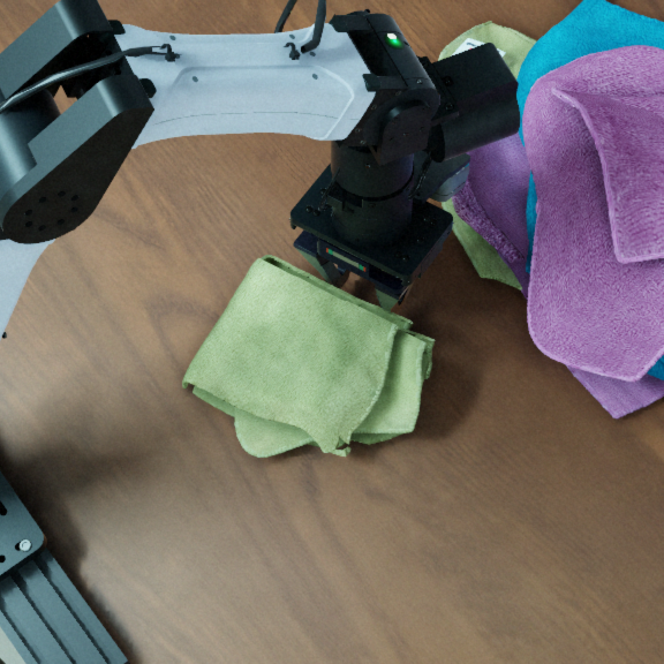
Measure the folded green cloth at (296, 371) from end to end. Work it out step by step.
True size ~ 17.5 cm
Edges: (210, 330), (414, 427)
Apparent size = sqrt((414 - 210)**2 + (427 - 330)**2) = 226 px
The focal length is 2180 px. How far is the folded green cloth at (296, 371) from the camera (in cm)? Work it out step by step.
Depth = focal length * true size / apparent size = 2180 * 17.5 / 226 = 168.8 cm
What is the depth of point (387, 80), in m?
1.388
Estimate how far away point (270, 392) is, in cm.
159.8
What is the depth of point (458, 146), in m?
1.491
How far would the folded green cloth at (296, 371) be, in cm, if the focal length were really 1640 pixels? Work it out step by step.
Depth = focal length * true size / apparent size = 1640 * 17.5 / 226 = 127.0 cm
